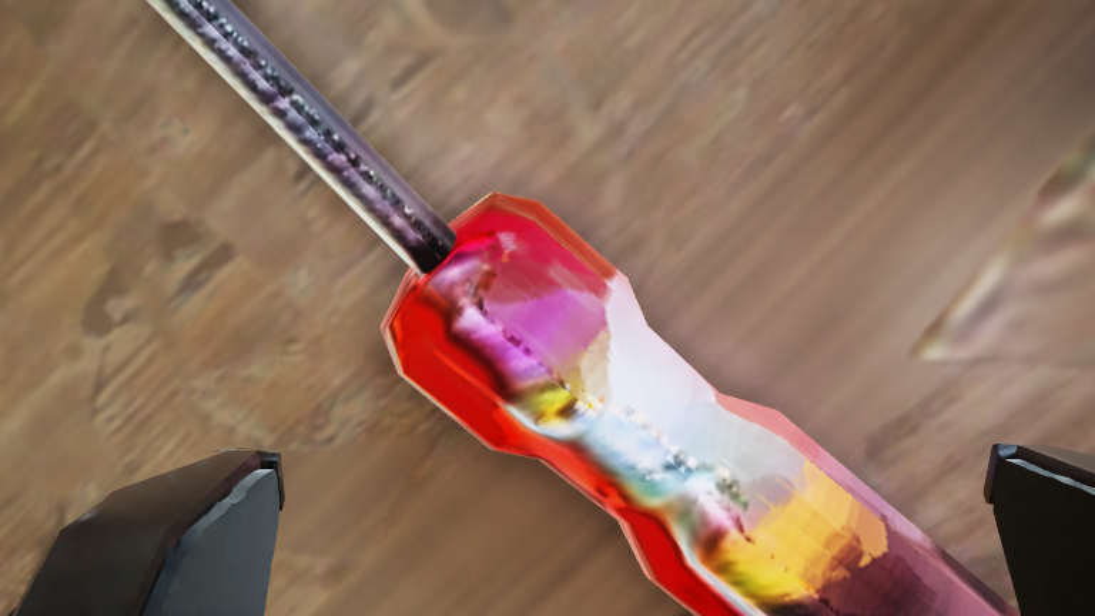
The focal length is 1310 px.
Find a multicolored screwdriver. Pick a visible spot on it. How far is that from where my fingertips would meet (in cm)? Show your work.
Where the fingertips would meet: pixel (648, 469), depth ≈ 11.6 cm
Multicolored screwdriver: pixel (660, 458), depth ≈ 14.5 cm
Ahead = object depth - fingertip depth = 14.5 - 11.6 = 2.9 cm
Right of the fingertips ≈ 0.4 cm
Down from the fingertips ≈ 0.2 cm
Total distance = √(ahead² + right² + down²) = √(2.9² + 0.4² + 0.2²) = 2.9 cm
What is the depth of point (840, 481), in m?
0.16
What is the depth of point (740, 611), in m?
0.15
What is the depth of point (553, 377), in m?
0.14
